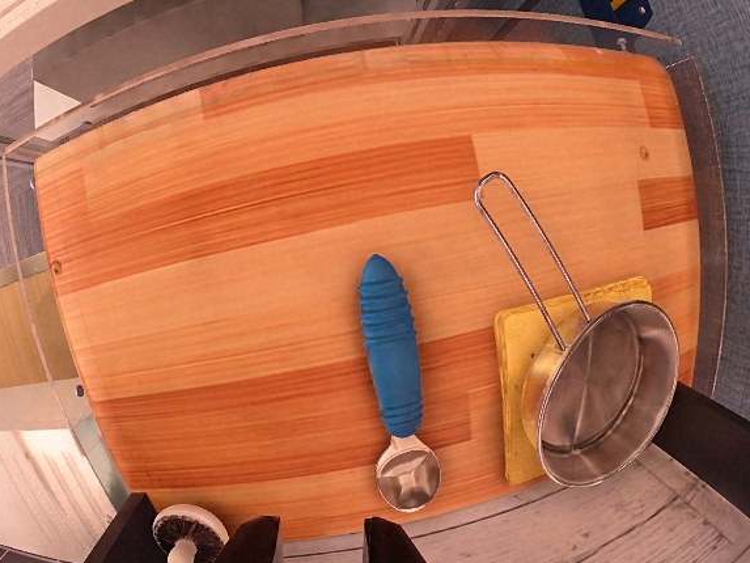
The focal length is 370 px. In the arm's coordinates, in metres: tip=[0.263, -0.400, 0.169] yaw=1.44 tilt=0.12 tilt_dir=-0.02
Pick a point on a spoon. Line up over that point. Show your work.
Spoon: at (401, 469)
Going straight down, the gripper lands at: (322, 423)
Gap right in the picture ≈ 0.041 m
Gap up in the picture ≈ -0.028 m
Picture right, in the arm's axes = (cos(yaw), sin(yaw)) = (cos(1.44), sin(1.44)) = (0.130, 0.991)
Picture up, in the arm's axes = (-sin(yaw), cos(yaw)) = (-0.991, 0.130)
Move = gap right * picture right + gap up * picture up = 0.041 * (0.130, 0.991) + (-0.028) * (-0.991, 0.130) = (0.033, 0.037) m
New position = tip + move = (0.263, -0.400) + (0.033, 0.037) = (0.296, -0.363) m
Distance to move = sqrt(0.033^2 + 0.037^2) = 0.050 m
Lined up already (within 0.02 m)? 0.050 >= 0.02, so no
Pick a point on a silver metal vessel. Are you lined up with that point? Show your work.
Silver metal vessel: at (623, 385)
Going straight down, the gripper lands at: (322, 423)
Gap right in the picture ≈ 0.177 m
Gap up in the picture ≈ 0.010 m
Picture right, in the arm's axes = (cos(yaw), sin(yaw)) = (cos(1.44), sin(1.44)) = (0.130, 0.991)
Picture up, in the arm's axes = (-sin(yaw), cos(yaw)) = (-0.991, 0.130)
Move = gap right * picture right + gap up * picture up = 0.177 * (0.130, 0.991) + 0.010 * (-0.991, 0.130) = (0.013, 0.177) m
New position = tip + move = (0.263, -0.400) + (0.013, 0.177) = (0.276, -0.223) m
Distance to move = sqrt(0.013^2 + 0.177^2) = 0.177 m
Lined up (within 0.02 m)? 0.177 >= 0.02, so no
